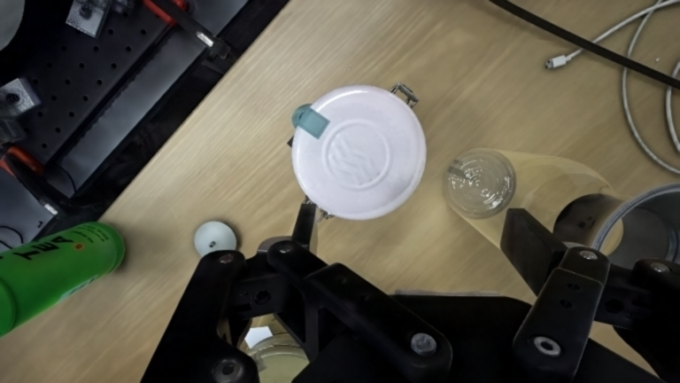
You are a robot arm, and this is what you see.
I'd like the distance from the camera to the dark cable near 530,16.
Around 14.4 inches.
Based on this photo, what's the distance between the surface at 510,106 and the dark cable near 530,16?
Around 3.7 inches.
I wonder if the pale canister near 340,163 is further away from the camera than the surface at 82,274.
No.
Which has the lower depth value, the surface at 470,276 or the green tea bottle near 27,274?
The green tea bottle near 27,274.
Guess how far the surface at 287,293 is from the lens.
Around 4.6 inches.
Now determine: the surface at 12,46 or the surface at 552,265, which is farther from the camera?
The surface at 12,46.
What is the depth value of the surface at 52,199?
Around 15.3 inches.
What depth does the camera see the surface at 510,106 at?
Around 15.7 inches.
